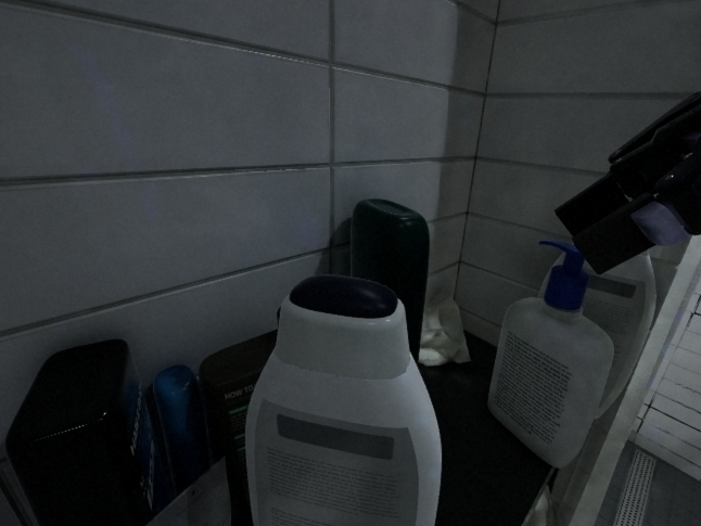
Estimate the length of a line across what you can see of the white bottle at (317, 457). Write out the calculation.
Actual size ≈ 9.8 cm
Opposite edges: (246, 457), (441, 457)
Apparent size = 441 - 246 = 195 px
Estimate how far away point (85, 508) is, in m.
0.148
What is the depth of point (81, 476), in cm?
14.4
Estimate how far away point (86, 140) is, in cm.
16.6
